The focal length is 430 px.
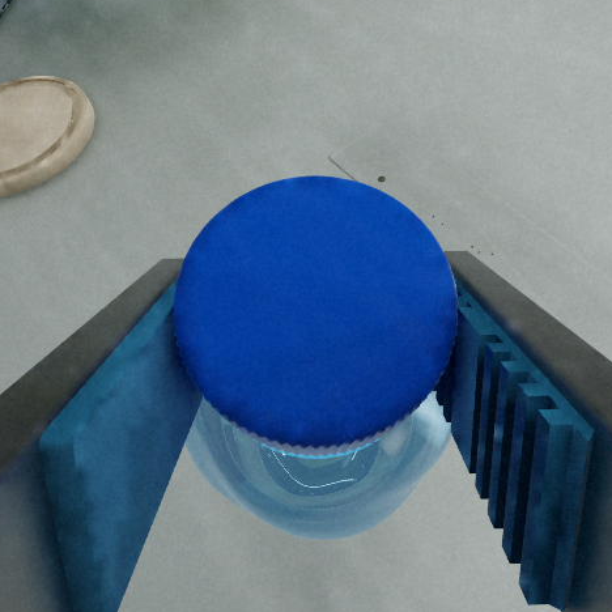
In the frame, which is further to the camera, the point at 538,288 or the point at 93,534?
the point at 538,288

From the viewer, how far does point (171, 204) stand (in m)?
0.397

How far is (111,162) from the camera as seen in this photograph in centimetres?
42.5

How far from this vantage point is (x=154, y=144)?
429 millimetres

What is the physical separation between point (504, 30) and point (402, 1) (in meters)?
0.132

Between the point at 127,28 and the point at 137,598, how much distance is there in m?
0.592

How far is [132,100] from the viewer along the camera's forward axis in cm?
45.8

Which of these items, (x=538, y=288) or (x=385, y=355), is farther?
(x=538, y=288)

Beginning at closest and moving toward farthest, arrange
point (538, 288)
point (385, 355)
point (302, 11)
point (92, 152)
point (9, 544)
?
point (9, 544)
point (385, 355)
point (538, 288)
point (92, 152)
point (302, 11)

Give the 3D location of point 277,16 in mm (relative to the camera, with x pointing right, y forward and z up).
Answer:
(-36, 494, 373)

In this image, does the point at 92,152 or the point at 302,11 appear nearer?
the point at 92,152

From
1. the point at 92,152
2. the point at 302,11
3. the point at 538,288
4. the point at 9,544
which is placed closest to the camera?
the point at 9,544

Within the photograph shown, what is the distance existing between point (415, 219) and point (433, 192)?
33.5 centimetres

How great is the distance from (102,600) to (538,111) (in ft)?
1.589

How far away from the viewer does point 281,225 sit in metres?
0.065

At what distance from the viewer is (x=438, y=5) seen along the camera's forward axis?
47.4cm

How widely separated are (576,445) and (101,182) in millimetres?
460

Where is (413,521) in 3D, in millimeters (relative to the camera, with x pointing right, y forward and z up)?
(66, 289, -124)

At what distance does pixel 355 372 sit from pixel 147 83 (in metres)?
0.527

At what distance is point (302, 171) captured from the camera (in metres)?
0.397

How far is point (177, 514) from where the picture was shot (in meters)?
0.304

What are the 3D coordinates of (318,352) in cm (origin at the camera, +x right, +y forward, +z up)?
(0.2, 5.8, -0.5)

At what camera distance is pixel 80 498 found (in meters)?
0.041
